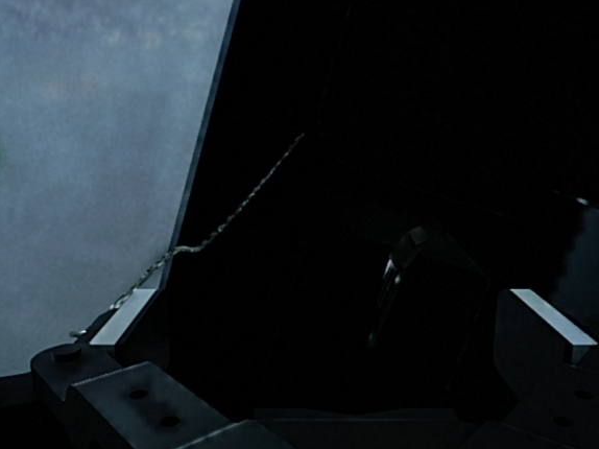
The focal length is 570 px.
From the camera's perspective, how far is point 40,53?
1.371 feet

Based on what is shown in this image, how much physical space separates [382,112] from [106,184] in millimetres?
570

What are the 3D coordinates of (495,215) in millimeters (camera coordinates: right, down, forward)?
(361, -16, 1050)

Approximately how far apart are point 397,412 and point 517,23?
90.9 cm

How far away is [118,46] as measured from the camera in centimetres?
41.3

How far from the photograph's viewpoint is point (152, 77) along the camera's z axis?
1.367ft

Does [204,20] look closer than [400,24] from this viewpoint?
Yes

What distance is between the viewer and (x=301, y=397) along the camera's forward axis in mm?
702

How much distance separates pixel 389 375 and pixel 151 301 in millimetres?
598

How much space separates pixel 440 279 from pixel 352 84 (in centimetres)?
38.3

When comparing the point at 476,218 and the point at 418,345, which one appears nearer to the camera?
the point at 418,345

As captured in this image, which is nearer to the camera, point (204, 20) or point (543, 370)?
point (543, 370)

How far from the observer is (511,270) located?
0.89m

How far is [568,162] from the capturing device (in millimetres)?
908

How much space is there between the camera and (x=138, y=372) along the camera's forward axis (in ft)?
0.28

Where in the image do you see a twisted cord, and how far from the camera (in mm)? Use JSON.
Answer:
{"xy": [160, 263], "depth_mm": 426}

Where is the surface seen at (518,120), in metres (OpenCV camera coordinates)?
(0.345, -0.163, 0.900)

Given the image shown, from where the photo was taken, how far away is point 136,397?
0.08 meters
